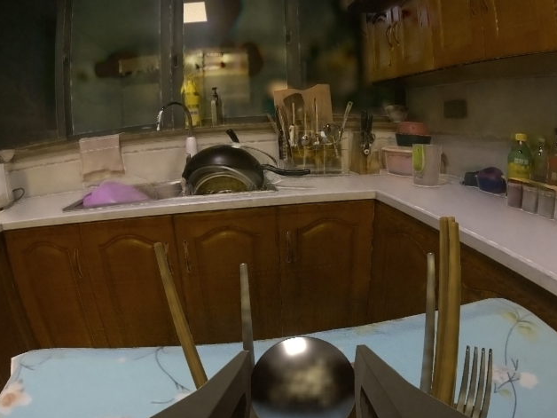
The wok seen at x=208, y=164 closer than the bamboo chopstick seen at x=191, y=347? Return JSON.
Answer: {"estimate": false}
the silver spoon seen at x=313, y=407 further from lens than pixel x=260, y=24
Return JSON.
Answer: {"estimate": false}
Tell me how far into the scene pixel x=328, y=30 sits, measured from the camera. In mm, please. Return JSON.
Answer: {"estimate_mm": 1731}
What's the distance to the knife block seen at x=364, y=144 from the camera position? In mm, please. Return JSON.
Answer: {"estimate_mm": 1579}
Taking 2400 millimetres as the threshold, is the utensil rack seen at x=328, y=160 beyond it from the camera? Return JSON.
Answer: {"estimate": false}
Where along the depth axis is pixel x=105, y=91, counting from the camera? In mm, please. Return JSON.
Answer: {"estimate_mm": 1609}
